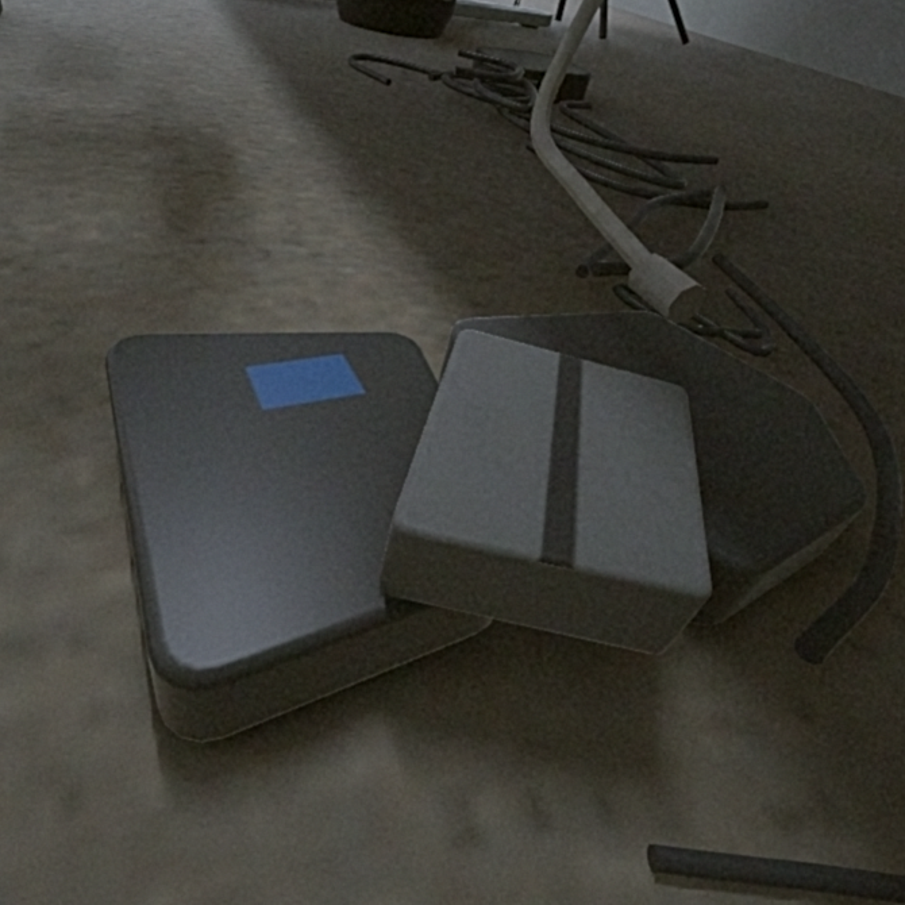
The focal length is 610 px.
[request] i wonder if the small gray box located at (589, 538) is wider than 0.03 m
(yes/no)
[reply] Yes
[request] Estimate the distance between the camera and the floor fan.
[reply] Around 0.899 m.
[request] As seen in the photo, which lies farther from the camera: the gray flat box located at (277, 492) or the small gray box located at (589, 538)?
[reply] I'd go with the gray flat box.
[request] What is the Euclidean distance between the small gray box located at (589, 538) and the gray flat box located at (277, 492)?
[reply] About 0.079 m, straight-line.
